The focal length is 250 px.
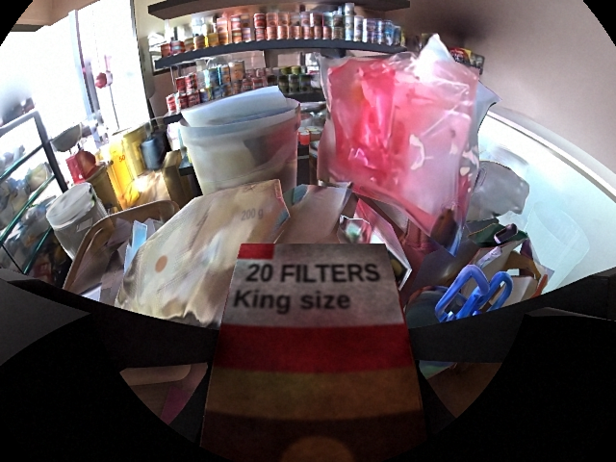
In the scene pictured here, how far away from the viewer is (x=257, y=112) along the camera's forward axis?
0.997ft

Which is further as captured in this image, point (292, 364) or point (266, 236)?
point (266, 236)

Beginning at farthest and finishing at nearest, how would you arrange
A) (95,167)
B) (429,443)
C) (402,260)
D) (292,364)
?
(95,167) > (402,260) > (292,364) > (429,443)

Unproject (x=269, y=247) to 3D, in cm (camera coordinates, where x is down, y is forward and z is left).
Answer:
(0.6, 9.4, 1.5)

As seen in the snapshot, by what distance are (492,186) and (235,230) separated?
11.13 inches

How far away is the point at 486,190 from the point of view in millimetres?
233

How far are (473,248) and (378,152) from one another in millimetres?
170

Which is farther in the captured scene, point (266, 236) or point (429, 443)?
point (266, 236)

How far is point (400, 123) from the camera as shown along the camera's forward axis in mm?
255

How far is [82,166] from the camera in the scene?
116.6 centimetres

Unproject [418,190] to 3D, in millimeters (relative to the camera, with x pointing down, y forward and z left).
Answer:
(-41, 229, -110)

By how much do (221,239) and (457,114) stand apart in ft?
0.958

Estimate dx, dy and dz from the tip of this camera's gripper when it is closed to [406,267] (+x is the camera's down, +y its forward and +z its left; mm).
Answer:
(-16, 97, -74)

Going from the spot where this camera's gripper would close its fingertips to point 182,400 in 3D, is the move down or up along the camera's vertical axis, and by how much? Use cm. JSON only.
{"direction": "down", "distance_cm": 15.0}

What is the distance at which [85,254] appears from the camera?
0.254 meters

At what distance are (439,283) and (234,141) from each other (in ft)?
0.985

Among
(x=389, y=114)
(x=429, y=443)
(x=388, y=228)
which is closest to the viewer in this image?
(x=429, y=443)

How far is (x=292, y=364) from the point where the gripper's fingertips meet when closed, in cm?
2.4

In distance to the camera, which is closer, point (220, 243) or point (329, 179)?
point (220, 243)

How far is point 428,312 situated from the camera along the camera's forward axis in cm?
19.3

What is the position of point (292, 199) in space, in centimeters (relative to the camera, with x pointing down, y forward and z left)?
(-3.4, 26.3, 1.7)

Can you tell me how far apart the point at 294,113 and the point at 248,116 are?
0.265 ft

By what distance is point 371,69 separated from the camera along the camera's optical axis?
29.1 cm

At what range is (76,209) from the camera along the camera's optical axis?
10.89 inches

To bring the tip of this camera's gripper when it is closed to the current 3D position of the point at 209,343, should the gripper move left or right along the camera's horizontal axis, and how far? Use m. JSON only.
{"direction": "left", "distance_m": 0.029}

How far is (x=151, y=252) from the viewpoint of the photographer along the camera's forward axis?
17.5 cm

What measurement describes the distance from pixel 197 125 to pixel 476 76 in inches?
15.77
